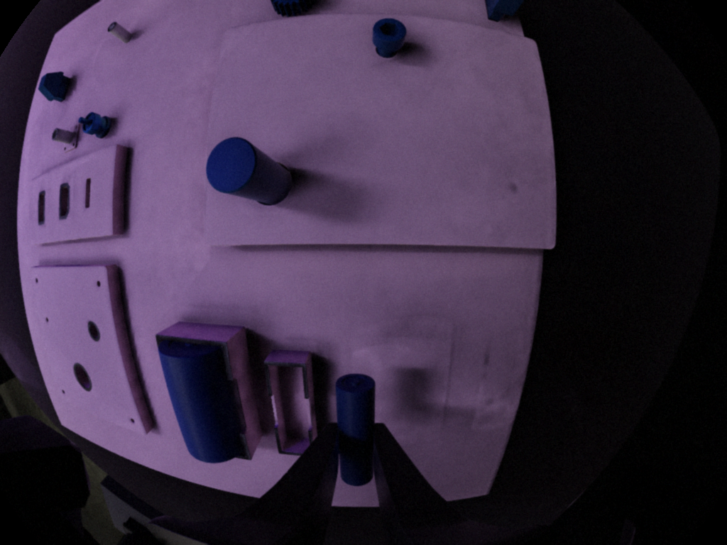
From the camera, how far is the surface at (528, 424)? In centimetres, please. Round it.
14 cm.

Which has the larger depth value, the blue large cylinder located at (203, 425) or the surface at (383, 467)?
The blue large cylinder located at (203, 425) is more distant.

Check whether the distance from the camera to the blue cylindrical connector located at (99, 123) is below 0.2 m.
Yep

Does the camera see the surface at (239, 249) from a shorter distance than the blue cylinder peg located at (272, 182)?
Nope

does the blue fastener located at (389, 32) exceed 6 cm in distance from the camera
Yep

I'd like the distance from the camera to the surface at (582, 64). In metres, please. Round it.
Close to 0.11 m.

